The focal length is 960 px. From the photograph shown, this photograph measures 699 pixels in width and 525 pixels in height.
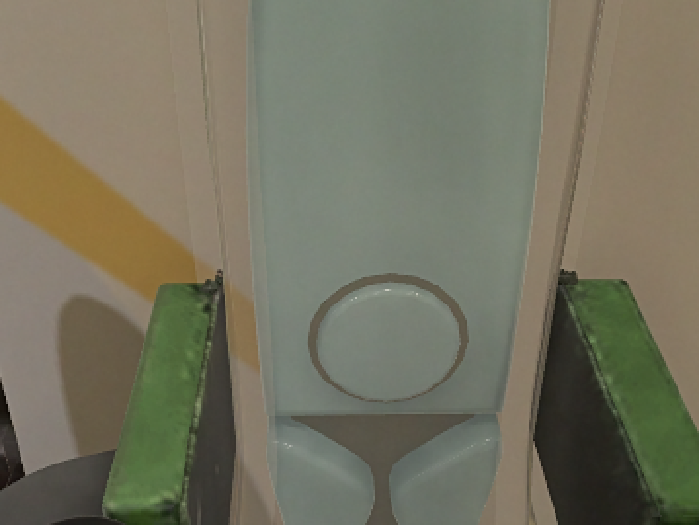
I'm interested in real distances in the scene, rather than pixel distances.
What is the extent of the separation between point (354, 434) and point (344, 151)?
0.132 ft

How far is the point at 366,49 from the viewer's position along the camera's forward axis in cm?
9.0

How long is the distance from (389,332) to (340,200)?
1.7cm

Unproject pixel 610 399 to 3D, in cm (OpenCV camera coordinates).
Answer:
(2.4, 1.2, 8.8)

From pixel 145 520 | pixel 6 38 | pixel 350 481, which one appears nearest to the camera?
pixel 145 520

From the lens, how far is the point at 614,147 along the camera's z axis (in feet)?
0.341

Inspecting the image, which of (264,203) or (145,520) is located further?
(264,203)

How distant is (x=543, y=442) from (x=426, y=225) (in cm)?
3.1

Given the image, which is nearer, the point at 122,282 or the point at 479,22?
the point at 479,22

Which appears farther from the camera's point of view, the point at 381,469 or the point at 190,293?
the point at 381,469

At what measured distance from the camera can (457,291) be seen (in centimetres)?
10.5

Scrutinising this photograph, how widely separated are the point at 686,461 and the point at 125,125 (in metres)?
0.063

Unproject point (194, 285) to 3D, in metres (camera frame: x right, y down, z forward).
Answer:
(-0.017, 0.003, 0.103)

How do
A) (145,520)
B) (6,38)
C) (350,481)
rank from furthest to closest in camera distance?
(350,481)
(6,38)
(145,520)

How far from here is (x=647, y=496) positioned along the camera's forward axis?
0.252 ft

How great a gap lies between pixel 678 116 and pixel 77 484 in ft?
0.230

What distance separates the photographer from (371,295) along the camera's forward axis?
0.103 m

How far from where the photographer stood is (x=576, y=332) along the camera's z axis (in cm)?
9.7

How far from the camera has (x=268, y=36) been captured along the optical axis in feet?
0.291

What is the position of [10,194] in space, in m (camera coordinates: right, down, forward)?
(-0.037, -0.007, 0.104)

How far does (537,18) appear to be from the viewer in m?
0.089

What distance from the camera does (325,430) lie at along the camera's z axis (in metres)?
0.119
